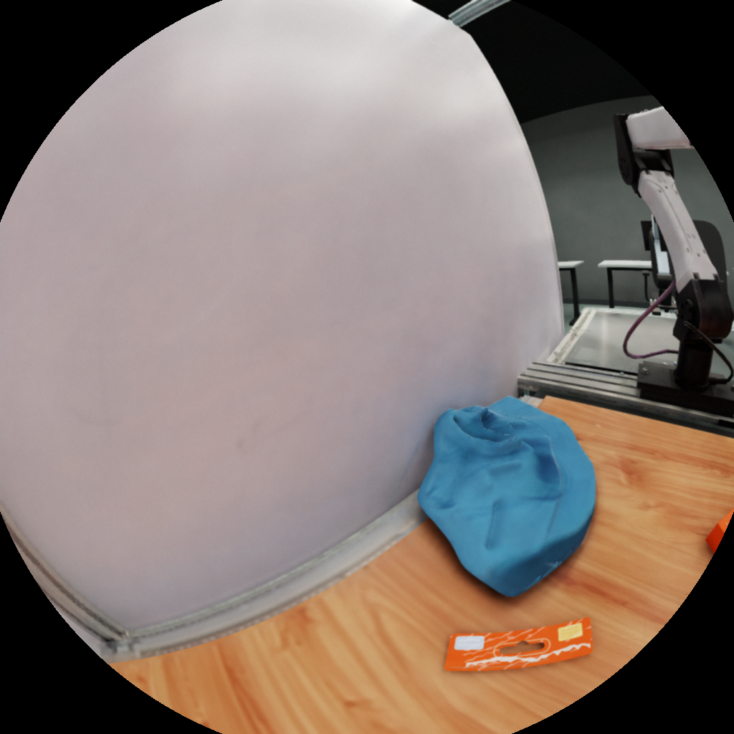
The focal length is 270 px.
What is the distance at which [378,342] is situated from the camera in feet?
0.853

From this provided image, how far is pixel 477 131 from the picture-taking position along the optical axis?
1.037 feet

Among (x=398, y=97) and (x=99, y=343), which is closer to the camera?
(x=99, y=343)

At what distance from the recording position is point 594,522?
15.1 centimetres

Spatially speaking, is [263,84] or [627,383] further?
[627,383]

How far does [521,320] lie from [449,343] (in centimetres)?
21.0

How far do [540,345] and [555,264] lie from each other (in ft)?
0.726

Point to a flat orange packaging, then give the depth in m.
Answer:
[489,646], 0.097 m

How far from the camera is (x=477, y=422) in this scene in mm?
283

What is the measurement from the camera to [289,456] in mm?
225

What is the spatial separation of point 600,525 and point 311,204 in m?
0.379

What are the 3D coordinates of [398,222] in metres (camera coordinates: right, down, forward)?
(0.033, -0.150, 0.254)

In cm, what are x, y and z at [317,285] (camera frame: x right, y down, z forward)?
(-4.2, -6.8, 21.9)

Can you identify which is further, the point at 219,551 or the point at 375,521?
the point at 375,521

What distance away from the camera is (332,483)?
253 millimetres

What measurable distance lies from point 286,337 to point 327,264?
0.071 m

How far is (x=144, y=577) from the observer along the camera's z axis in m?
0.146

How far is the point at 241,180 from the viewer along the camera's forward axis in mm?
167
